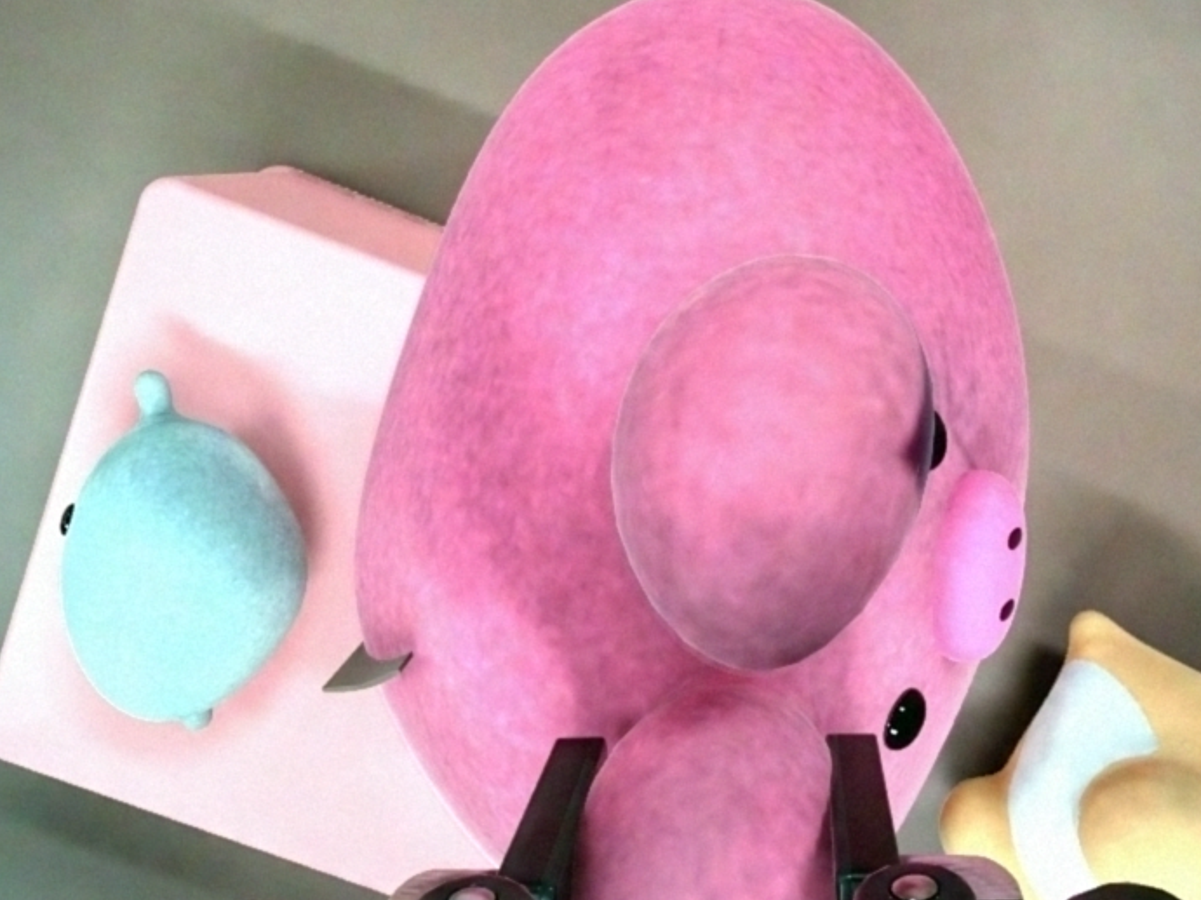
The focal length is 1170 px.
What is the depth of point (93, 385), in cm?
39.8
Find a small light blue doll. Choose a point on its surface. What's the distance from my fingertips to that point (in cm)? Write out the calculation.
Where the fingertips would meet: at (719, 810), depth ≈ 15.9 cm
Small light blue doll: at (194, 582), depth ≈ 34.7 cm
Forward = object depth − fingertip depth = 34.7 − 15.9 = 18.8 cm
Right of the fingertips ≈ -16.5 cm
Down from the fingertips ≈ -0.6 cm
Straight-line distance = √(forward² + right² + down²) = √(18.8² + (-16.5)² + (-0.6)²) = 25.0 cm
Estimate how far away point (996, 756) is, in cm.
52.8
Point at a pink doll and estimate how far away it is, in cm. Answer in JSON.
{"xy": [756, 436], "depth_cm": 10.4}
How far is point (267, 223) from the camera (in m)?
0.39
